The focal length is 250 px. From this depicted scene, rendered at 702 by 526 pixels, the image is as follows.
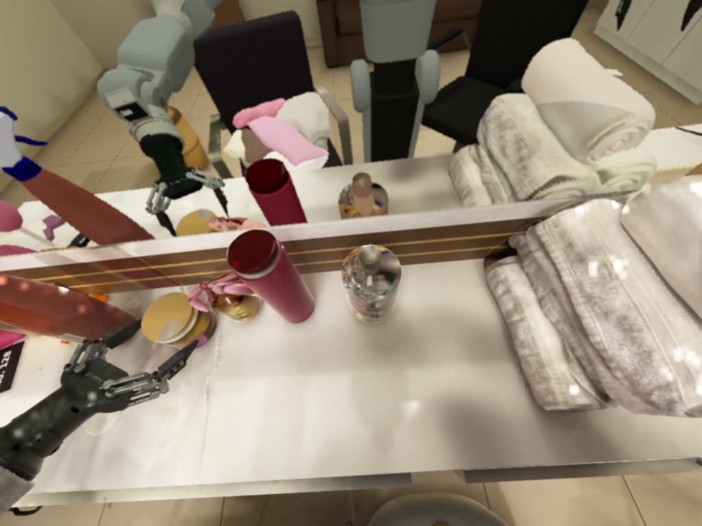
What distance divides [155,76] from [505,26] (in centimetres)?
25.7

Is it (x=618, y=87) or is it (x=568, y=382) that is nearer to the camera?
(x=618, y=87)

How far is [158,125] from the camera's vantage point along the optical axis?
220mm

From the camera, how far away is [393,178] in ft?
0.94

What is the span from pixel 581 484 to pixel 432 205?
1.36 m

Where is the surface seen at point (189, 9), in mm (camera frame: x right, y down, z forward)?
(-103, -161, 159)

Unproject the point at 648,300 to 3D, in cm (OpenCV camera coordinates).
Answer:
(29.1, 3.7, 24.5)

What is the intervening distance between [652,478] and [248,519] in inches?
61.75

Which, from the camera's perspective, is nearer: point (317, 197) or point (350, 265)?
point (317, 197)

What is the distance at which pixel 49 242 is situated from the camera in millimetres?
348

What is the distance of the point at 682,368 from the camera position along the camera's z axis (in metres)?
0.22

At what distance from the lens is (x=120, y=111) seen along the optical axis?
208mm

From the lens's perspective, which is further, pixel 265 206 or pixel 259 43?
pixel 265 206

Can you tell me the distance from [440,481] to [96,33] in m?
1.42

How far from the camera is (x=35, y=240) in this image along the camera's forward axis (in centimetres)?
34.2

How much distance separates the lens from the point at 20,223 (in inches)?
12.35

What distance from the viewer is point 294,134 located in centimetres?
23.4
